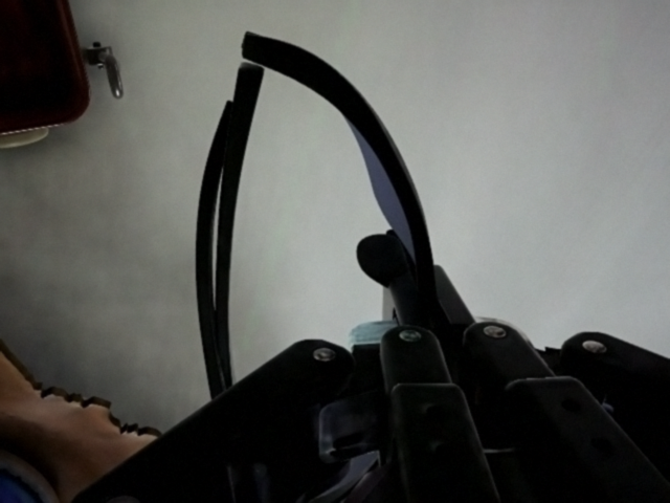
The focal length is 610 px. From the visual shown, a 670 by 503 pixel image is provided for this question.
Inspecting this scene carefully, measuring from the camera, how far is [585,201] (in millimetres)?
338

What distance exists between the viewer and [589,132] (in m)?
0.320

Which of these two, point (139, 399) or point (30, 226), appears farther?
point (139, 399)

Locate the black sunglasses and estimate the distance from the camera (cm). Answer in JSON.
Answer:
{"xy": [225, 151], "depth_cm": 13.5}

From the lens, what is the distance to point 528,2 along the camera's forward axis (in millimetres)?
275

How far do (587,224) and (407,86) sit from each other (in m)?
0.147

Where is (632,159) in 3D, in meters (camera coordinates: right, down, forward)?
(0.166, -0.051, 0.340)

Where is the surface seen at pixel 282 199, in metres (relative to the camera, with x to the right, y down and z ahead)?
(-0.023, -0.022, 0.264)

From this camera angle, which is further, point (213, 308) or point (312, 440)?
point (213, 308)

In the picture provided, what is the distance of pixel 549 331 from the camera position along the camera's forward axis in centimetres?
36.7

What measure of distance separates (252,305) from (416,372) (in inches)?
6.90

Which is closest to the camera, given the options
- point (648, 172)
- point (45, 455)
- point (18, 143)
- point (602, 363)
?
point (602, 363)

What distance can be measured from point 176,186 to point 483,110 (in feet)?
0.480

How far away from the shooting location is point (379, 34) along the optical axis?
25.3cm

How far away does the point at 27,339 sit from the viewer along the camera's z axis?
0.797ft

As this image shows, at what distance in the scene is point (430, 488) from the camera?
0.259ft

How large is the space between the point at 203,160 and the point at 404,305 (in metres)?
0.132

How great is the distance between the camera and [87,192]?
231 millimetres
